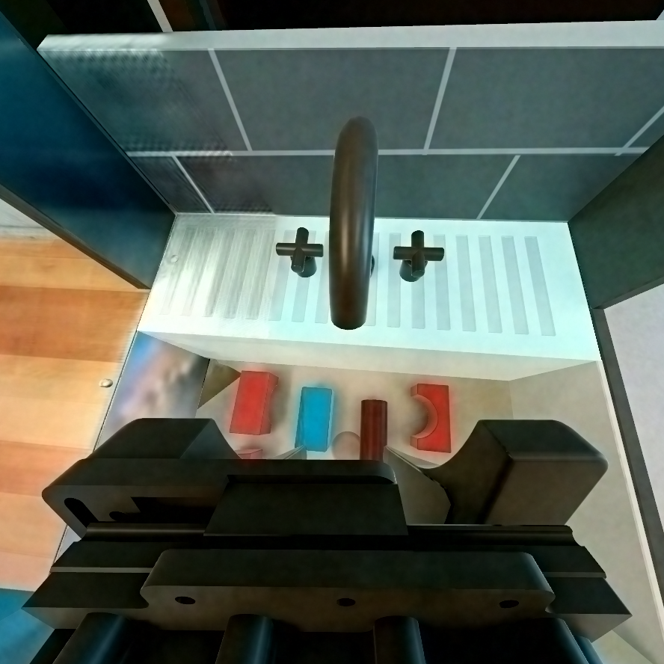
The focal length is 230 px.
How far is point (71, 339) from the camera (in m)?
0.178
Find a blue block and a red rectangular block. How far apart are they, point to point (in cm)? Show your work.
Blue block: pixel (311, 426), depth ≈ 21.0 cm
Red rectangular block: pixel (250, 397), depth ≈ 22.1 cm
Offset in the image plane ≈ 6.6 cm
Depth offset = 22.1 - 21.0 = 1.1 cm
Straight-line distance = √(offset in the image plane² + depth offset²) = √(6.6² + 1.1²) = 6.7 cm
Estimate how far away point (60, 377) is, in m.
0.169
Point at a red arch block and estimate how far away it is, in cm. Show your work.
Pixel: (425, 394)
Opposite edges: (430, 384), (430, 451)
Size in the image = 451 - 384 = 67 px
Actual size ≈ 5.9 cm
Depth = focal length · actual size / size in the image = 230 · 5.9 / 67 = 20.3 cm
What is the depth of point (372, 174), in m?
0.066
